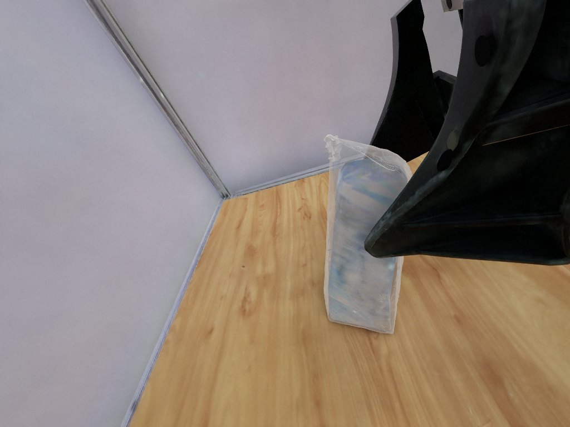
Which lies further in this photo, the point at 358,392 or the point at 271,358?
the point at 271,358

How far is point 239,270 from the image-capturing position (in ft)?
1.199

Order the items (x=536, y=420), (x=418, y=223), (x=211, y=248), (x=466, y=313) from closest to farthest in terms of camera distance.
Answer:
(x=418, y=223) → (x=536, y=420) → (x=466, y=313) → (x=211, y=248)

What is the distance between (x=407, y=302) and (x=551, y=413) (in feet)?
0.395

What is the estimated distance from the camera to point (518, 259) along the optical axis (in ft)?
0.251

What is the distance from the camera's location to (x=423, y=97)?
13.2 cm

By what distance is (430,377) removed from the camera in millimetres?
185

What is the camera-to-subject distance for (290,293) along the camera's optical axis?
0.973 ft

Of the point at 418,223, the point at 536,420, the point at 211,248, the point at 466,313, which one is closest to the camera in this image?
the point at 418,223

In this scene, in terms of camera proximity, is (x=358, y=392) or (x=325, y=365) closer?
(x=358, y=392)

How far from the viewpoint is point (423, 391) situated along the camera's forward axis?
18.0cm

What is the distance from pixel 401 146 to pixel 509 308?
0.790 ft

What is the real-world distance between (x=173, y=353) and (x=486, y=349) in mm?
424

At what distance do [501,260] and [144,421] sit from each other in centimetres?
41.9

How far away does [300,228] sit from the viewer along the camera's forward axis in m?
0.398

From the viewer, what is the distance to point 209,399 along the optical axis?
22.9 centimetres

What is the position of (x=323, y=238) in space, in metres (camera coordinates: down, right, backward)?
(0.052, 0.079, -0.359)

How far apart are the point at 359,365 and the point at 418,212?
21.9cm

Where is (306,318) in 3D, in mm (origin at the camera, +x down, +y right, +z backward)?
(160, 33, -261)

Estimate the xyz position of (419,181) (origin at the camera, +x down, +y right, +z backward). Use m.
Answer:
(-0.014, 0.059, -0.076)

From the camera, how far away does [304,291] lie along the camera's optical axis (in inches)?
11.49

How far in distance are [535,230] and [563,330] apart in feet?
0.774

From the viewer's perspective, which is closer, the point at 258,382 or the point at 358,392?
the point at 358,392
